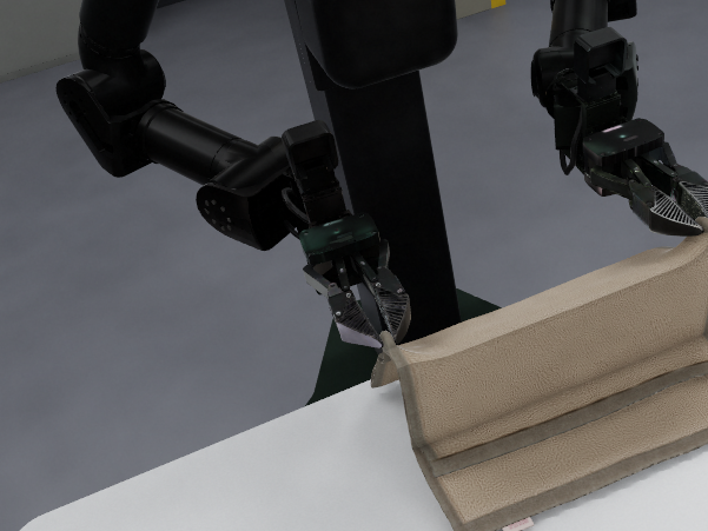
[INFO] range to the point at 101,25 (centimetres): 102
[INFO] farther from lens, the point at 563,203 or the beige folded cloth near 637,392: point at 563,203
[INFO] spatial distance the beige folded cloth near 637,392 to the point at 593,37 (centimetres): 37
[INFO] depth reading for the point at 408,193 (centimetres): 137
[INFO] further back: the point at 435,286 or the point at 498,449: point at 435,286
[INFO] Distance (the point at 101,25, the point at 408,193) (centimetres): 56
